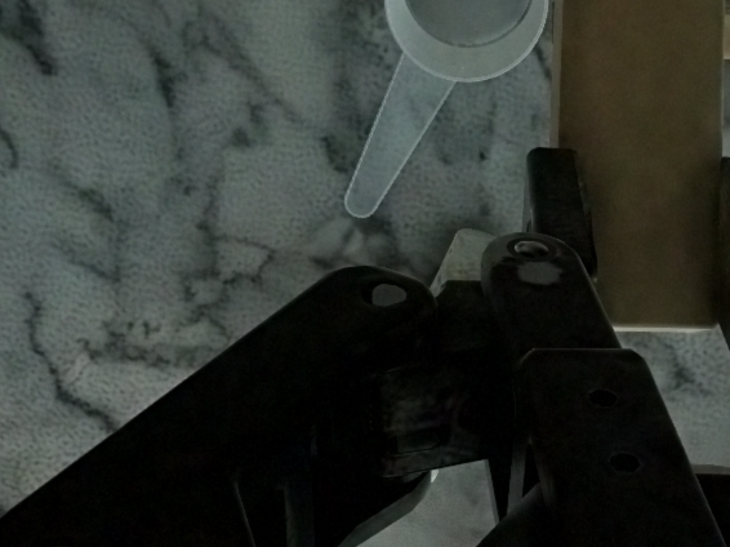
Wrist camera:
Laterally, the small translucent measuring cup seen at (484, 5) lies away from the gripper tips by two centimetres to the left.
